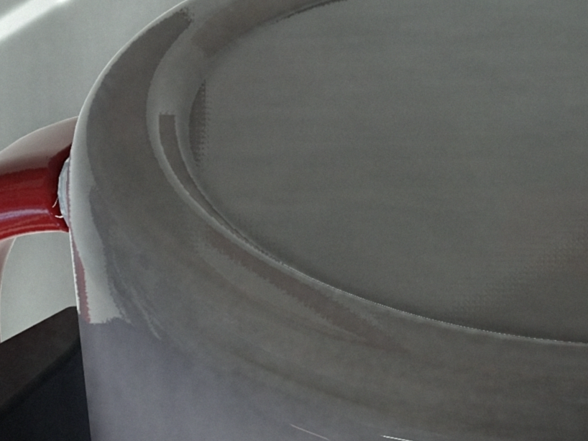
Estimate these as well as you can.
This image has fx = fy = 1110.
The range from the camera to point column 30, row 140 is 118mm.
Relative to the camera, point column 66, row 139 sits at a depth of 113mm.
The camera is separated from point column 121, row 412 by 75mm.
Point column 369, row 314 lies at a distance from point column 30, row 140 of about 67mm.
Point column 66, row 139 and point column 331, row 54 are 33mm apart.
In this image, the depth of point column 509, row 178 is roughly 76mm.
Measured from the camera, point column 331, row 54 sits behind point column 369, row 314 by 32mm.
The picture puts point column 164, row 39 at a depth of 91mm.
